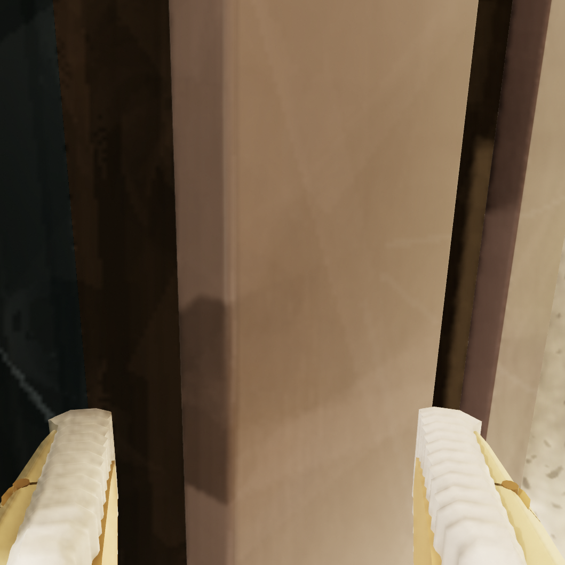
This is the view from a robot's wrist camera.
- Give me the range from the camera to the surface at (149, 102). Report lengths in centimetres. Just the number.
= 29.9
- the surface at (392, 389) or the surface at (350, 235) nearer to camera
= surface at (350, 235)
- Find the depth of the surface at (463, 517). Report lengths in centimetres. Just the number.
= 8.4
